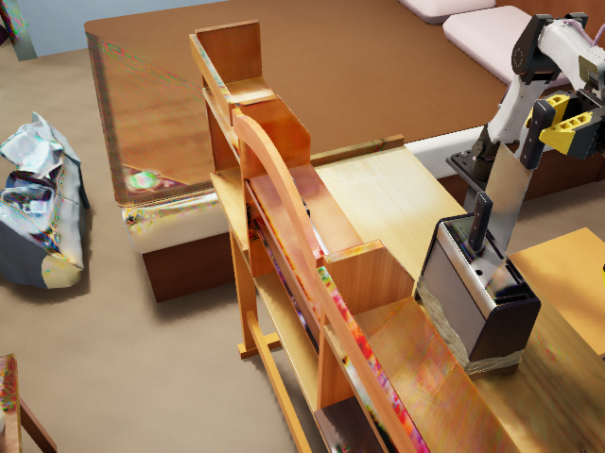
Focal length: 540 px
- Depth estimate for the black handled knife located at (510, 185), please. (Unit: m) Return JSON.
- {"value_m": 0.82}
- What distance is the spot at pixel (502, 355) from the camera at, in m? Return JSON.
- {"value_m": 0.91}
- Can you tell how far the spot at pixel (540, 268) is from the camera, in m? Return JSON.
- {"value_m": 1.52}
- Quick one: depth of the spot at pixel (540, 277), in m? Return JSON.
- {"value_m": 1.49}
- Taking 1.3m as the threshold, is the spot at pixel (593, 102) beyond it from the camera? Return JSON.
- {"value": false}
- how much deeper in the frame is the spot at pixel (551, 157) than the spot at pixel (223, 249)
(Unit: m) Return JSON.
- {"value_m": 0.31}
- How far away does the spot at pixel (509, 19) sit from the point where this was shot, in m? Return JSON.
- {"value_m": 2.40}
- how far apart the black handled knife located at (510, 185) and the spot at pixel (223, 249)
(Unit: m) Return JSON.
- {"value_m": 1.25}
